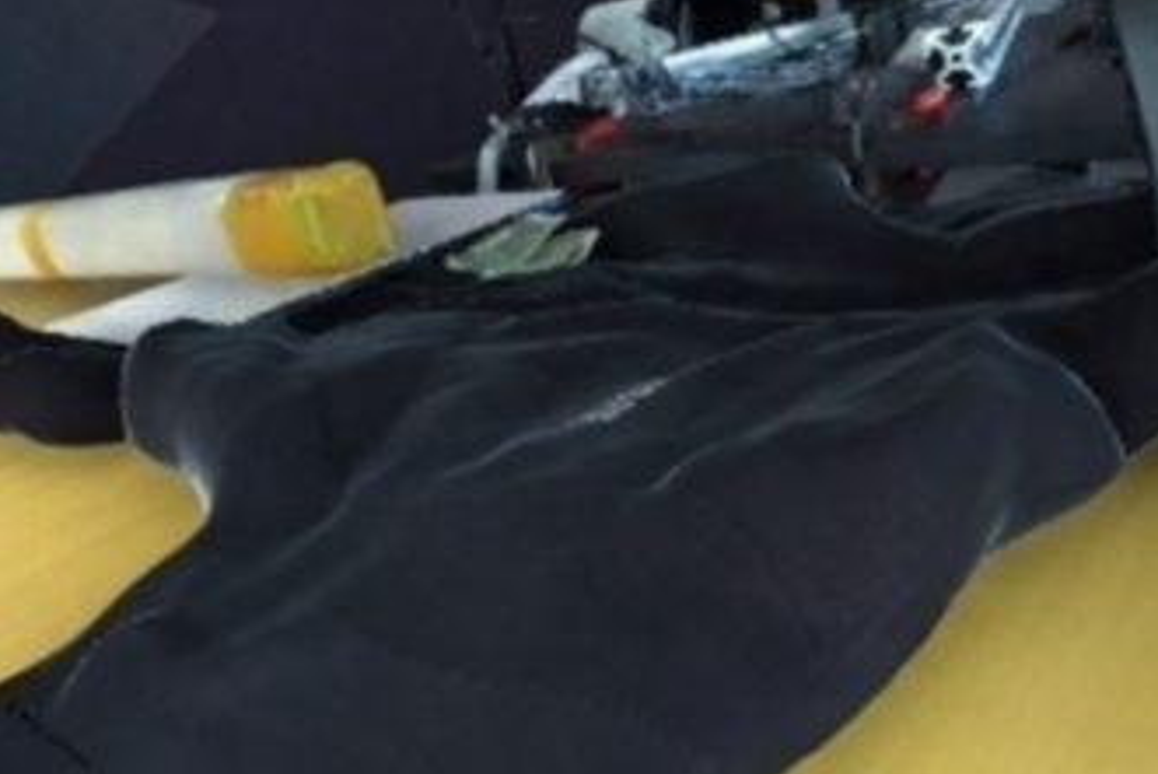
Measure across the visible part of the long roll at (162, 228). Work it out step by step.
True size ≈ 6.0 cm
Edges: (157, 186), (168, 275)
Size in the image = sqrt((168 - 157)^2 + (275 - 186)^2) = 90 px
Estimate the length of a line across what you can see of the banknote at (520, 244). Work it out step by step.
True size ≈ 9.7 cm
Edges: (444, 257), (598, 231)
Size in the image = sqrt((598 - 444)^2 + (257 - 231)^2) = 156 px
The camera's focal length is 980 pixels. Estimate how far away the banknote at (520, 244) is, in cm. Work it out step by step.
Depth = focal length * true size / size in the image = 980 * 9.7 / 156 = 60.9 cm
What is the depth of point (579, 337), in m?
0.389
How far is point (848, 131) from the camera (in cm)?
62.8
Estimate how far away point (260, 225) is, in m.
0.571
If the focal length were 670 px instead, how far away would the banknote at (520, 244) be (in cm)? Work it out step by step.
Depth = focal length * true size / size in the image = 670 * 9.7 / 156 = 41.7 cm
